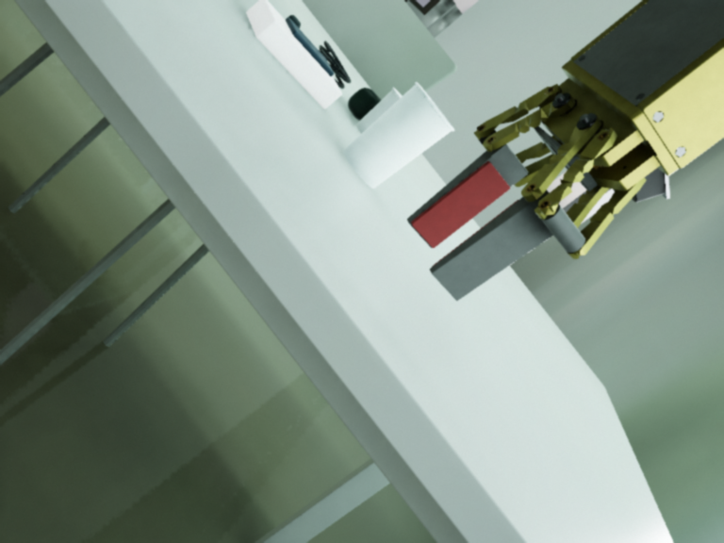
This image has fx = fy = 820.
> What's the difference between how far the surface at <611, 409> is and how far the surface at <486, 293> is from the camera?
Around 14.3 inches
> Looking at this photo, what's the depth of the tall white cup @ <378, 157>?
Around 28.8 inches
> I want the one farther from the camera, the white rectangular block @ <312, 72> or the surface at <188, 29>.
The white rectangular block @ <312, 72>
> Let me know the depth of the surface at <605, 444>.
Around 37.5 inches
> Could you check if the surface at <373, 382> is closer to the camera than 30 inches?
Yes
> How far off is the surface at <413, 49> from whoever took this picture?
Around 60.4 inches
